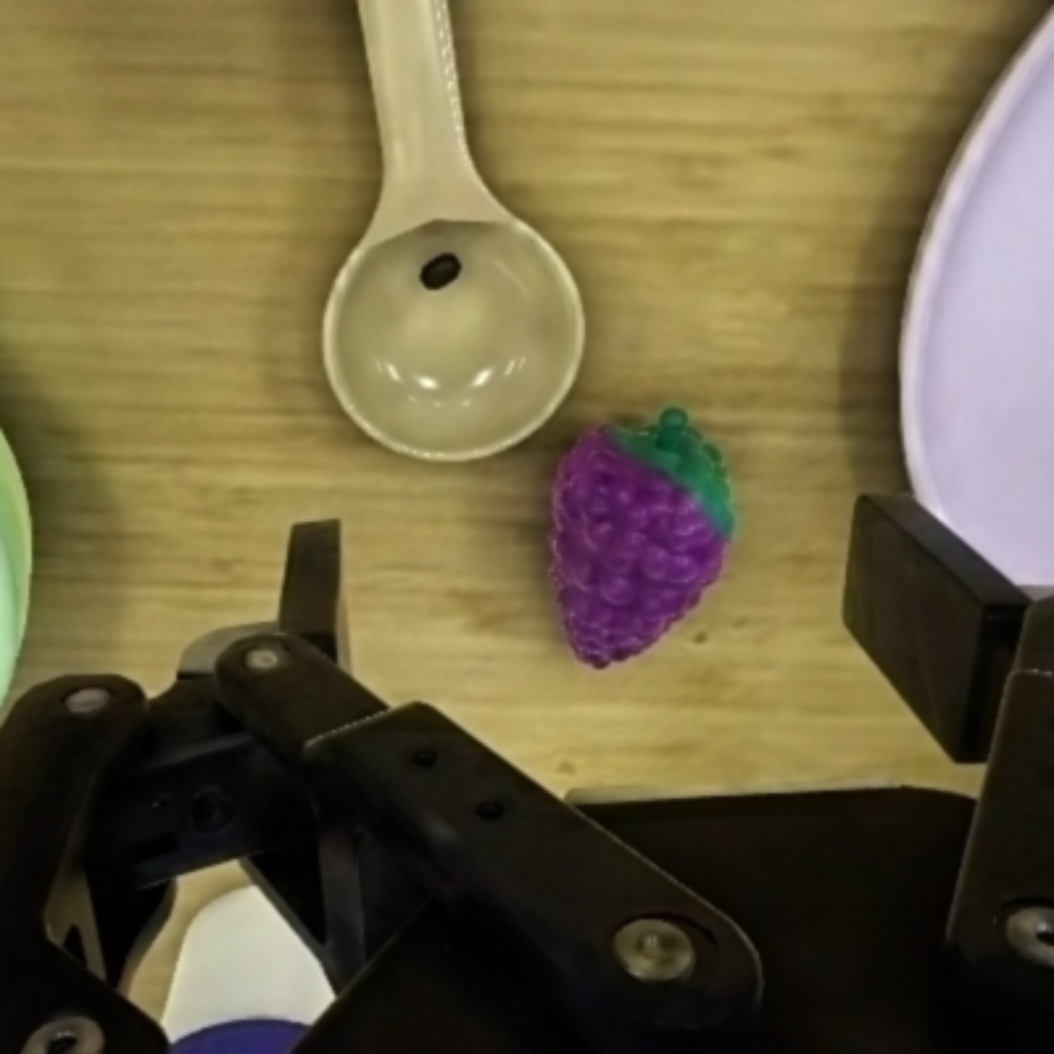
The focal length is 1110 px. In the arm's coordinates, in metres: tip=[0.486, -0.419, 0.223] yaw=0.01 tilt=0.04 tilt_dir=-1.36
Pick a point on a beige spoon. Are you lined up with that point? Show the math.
Beige spoon: pixel (486, 335)
Where the gripper would land: (492, 307)
Gap right in the image ≈ -0.002 m
Gap up in the image ≈ -0.008 m
Image right, in the arm's axes = (cos(yaw), sin(yaw)) = (cos(0.01), sin(0.01)) = (1.000, 0.010)
Image up, in the arm's axes = (-sin(yaw), cos(yaw)) = (-0.010, 1.000)
Move = gap right × image right + gap up × image up = -0.002 × (1.000, 0.010) + (-0.008) × (-0.010, 1.000) = (-0.002, -0.008) m
Goal = tip + move = (0.486, -0.419) + (-0.002, -0.008) = (0.484, -0.427) m
Distance to move = √((-0.002)² + (-0.008)²) = 0.008 m
Lined up (within 0.02 m)? 0.008 < 0.02, so yes
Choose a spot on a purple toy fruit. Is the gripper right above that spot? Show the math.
Purple toy fruit: pixel (678, 515)
Where the gripper would land: (492, 307)
Gap right in the image ≈ 0.042 m
Gap up in the image ≈ -0.044 m
Image right, in the arm's axes = (cos(yaw), sin(yaw)) = (cos(0.01), sin(0.01)) = (1.000, 0.010)
Image up, in the arm's axes = (-sin(yaw), cos(yaw)) = (-0.010, 1.000)
Move = gap right × image right + gap up × image up = 0.042 × (1.000, 0.010) + (-0.044) × (-0.010, 1.000) = (0.042, -0.044) m
Goal = tip + move = (0.486, -0.419) + (0.042, -0.044) = (0.528, -0.463) m
Distance to move = √(0.042² + (-0.044)²) = 0.061 m
Lined up (within 0.02 m)? 0.061 ≥ 0.02, so no
